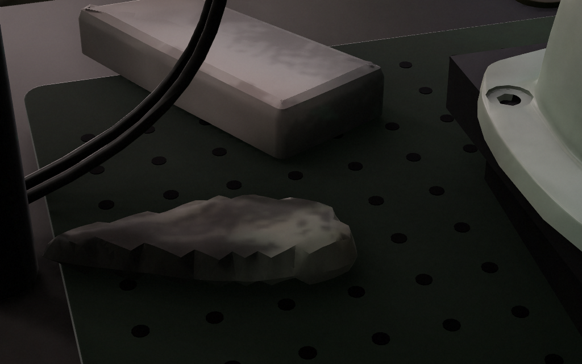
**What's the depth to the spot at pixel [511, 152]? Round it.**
15 in.

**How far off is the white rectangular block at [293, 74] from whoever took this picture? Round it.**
19 in.

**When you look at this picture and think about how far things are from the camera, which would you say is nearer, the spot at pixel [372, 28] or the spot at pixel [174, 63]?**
The spot at pixel [174, 63].

